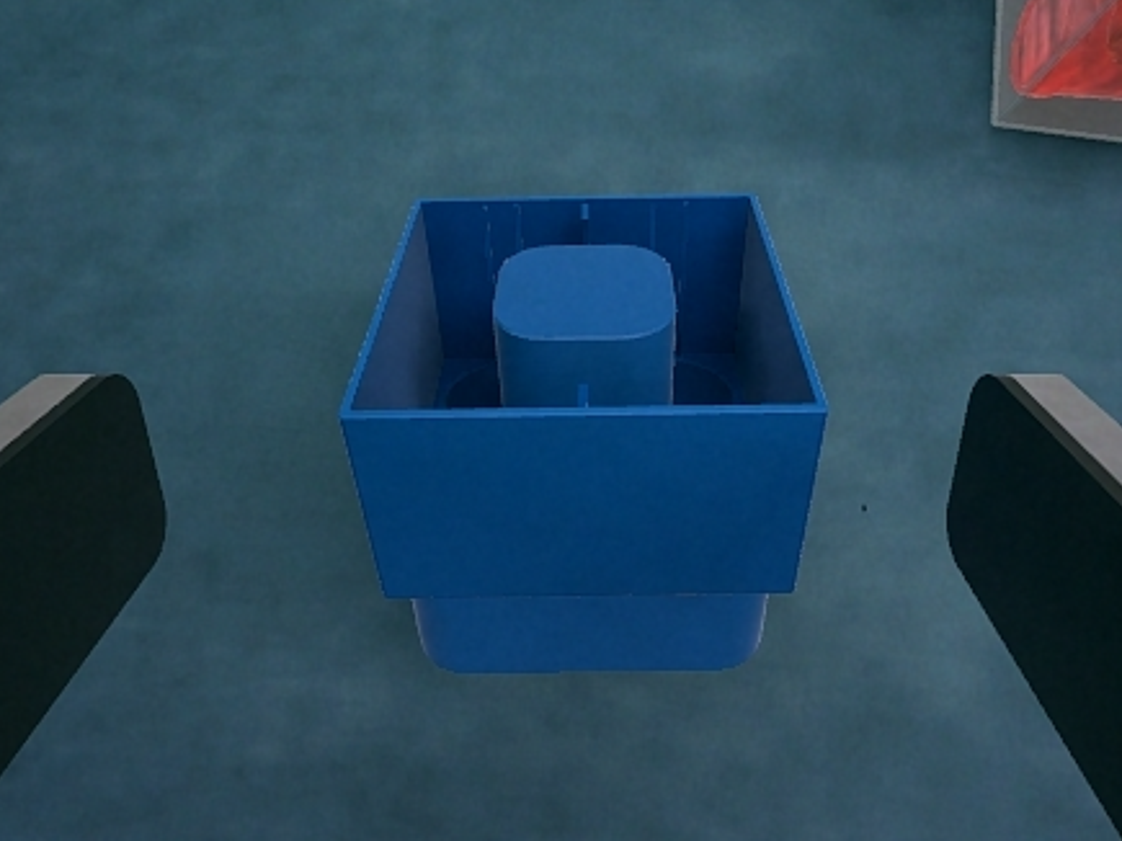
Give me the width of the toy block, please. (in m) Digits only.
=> 0.062
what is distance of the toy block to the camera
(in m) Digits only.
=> 0.119
